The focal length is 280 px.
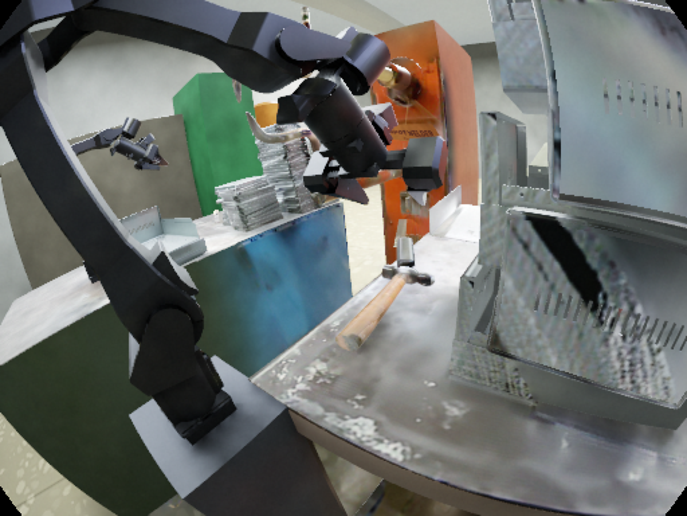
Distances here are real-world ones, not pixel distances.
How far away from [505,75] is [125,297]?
282 millimetres

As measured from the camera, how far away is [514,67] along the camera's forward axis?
11.9 centimetres

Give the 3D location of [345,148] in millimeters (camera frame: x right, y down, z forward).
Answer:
(2, -110, 272)

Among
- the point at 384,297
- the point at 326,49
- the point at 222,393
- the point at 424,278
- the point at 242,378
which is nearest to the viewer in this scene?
the point at 326,49

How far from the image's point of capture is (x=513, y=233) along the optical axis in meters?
0.148

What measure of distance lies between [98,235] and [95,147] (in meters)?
0.874

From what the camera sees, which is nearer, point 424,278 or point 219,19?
point 219,19

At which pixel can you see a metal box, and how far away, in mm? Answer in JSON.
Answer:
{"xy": [647, 285], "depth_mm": 90}

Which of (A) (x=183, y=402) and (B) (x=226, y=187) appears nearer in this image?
(A) (x=183, y=402)

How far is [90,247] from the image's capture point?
0.459ft

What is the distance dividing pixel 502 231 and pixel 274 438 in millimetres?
264

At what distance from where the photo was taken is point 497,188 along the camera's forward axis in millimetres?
161

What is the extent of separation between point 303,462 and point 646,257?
366 millimetres

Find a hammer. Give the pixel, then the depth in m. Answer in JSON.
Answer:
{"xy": [354, 337], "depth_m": 0.294}

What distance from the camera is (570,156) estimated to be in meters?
0.096

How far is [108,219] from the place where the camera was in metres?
0.146

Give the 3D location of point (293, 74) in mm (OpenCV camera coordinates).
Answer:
(-41, -151, 198)

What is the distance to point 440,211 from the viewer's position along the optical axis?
626 mm

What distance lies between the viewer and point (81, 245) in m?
0.135
